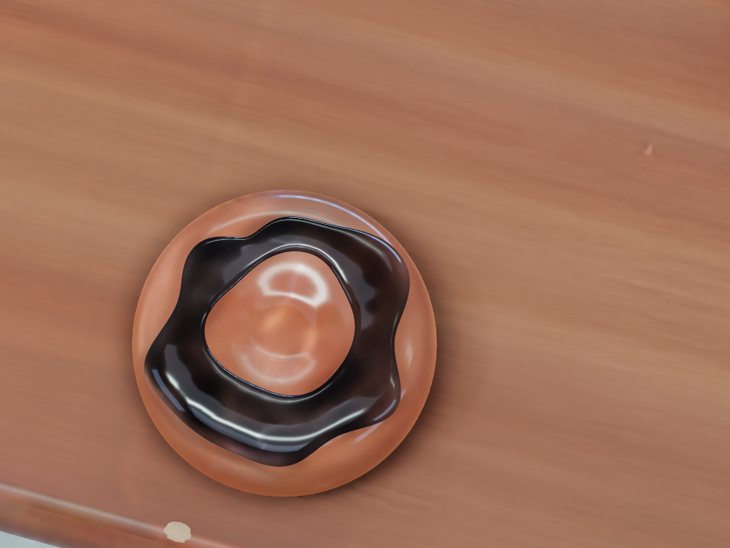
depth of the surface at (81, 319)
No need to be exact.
Depth: 55 centimeters.

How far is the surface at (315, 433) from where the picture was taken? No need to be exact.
About 52 centimeters.

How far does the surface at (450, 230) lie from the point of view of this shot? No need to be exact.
I'd say 56 centimeters.

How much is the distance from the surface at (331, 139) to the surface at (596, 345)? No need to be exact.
~7 centimeters

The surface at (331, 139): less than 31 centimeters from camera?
no

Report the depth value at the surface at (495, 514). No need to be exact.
About 54 centimeters.

